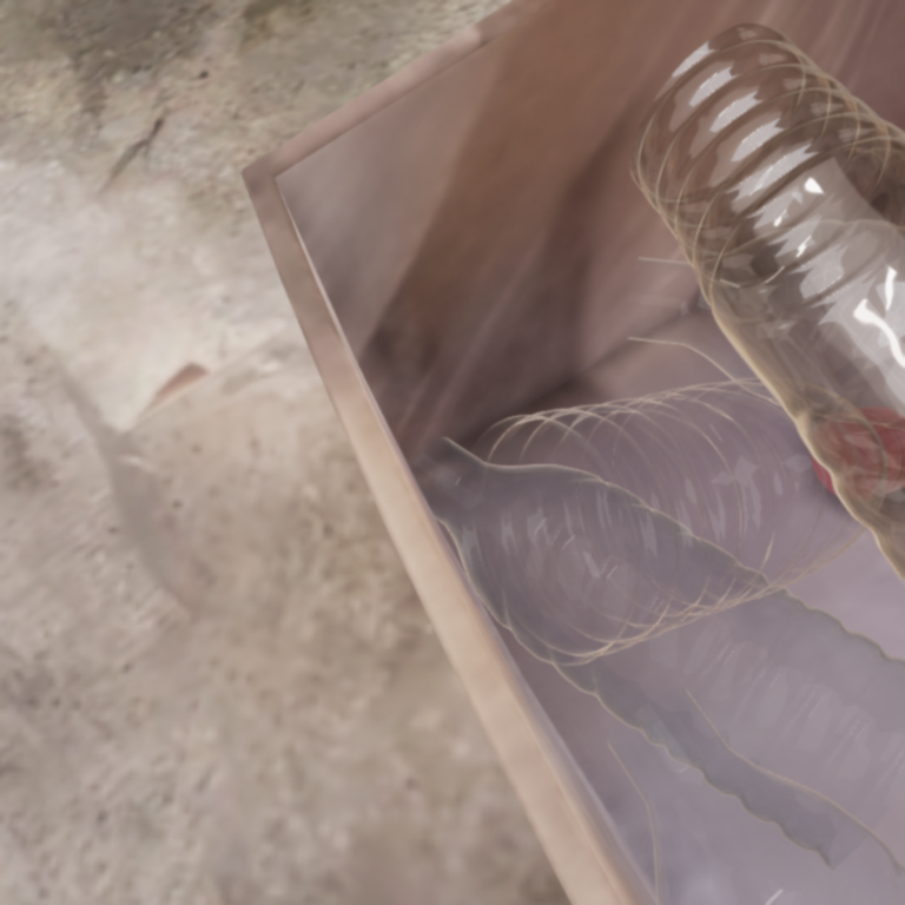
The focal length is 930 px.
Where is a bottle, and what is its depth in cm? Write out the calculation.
Pixel: (694, 539)
Edges: (611, 402), (693, 620)
Apparent size = sqrt((693 - 611)^2 + (620 - 402)^2) = 233 px
True size ≈ 5.9 cm
Distance = focal length * true size / apparent size = 930 * 5.9 / 233 = 23.5 cm
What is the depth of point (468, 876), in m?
0.31
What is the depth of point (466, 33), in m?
0.21
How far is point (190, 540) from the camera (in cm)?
37.4
